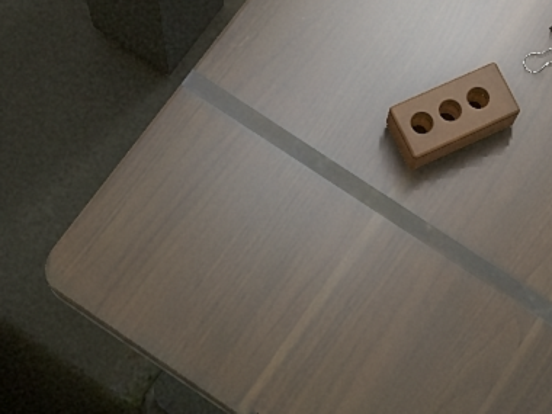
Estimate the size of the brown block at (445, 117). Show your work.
True size ≈ 11.5 cm
Opposite edges: (395, 141), (509, 89)
Apparent size = √((509 − 395)² + (141 − 89)²) = 125 px
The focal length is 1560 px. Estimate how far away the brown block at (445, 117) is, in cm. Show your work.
Depth = focal length × true size / apparent size = 1560 × 11.5 / 125 = 143.5 cm
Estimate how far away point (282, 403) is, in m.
1.34
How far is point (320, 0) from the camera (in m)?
1.47
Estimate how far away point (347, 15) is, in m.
1.47
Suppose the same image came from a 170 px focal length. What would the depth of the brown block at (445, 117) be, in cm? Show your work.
Depth = focal length × true size / apparent size = 170 × 11.5 / 125 = 15.6 cm
